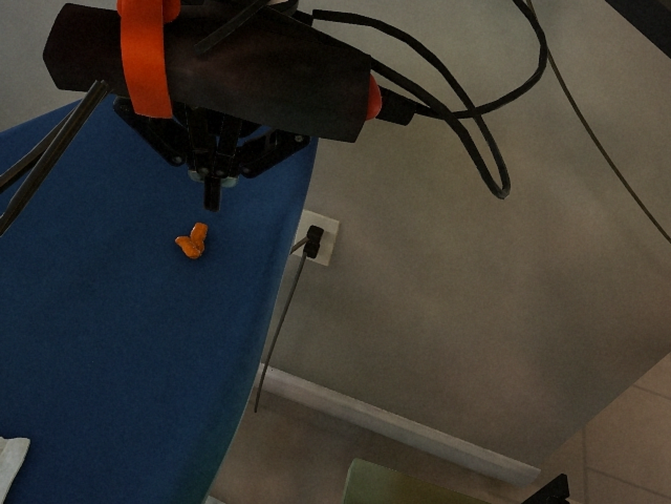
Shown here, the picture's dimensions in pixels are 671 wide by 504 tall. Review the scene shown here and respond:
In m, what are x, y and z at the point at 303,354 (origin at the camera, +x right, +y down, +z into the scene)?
(-0.073, 0.234, 1.241)

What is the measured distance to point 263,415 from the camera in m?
1.326

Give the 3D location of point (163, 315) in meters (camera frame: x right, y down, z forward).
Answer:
(-0.130, 0.048, 0.408)

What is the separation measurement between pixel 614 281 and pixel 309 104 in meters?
0.777

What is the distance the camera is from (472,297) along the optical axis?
96.7cm

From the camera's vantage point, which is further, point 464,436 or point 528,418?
point 464,436

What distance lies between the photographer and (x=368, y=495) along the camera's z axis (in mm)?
445

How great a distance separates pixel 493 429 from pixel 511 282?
46.9 centimetres

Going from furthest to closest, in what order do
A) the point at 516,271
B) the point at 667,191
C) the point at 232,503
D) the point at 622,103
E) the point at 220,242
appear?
the point at 232,503 > the point at 516,271 > the point at 667,191 > the point at 622,103 > the point at 220,242

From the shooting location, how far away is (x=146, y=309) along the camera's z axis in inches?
16.08

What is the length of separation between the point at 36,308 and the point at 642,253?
2.589ft

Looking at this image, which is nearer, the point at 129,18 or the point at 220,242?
the point at 129,18

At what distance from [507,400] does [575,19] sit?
778 mm

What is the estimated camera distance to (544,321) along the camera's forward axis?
95.6cm

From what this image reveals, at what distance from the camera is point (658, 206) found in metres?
0.748

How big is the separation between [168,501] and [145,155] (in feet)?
1.036

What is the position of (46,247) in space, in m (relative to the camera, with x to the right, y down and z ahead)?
(-0.226, -0.004, 0.424)

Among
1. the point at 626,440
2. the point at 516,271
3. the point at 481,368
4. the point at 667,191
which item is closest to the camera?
the point at 667,191

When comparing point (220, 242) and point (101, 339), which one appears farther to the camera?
point (220, 242)

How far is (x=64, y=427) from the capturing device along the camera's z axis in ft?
1.117

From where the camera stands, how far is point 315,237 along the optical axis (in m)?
0.934

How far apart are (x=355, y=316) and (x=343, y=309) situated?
0.030 m

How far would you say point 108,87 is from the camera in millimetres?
213
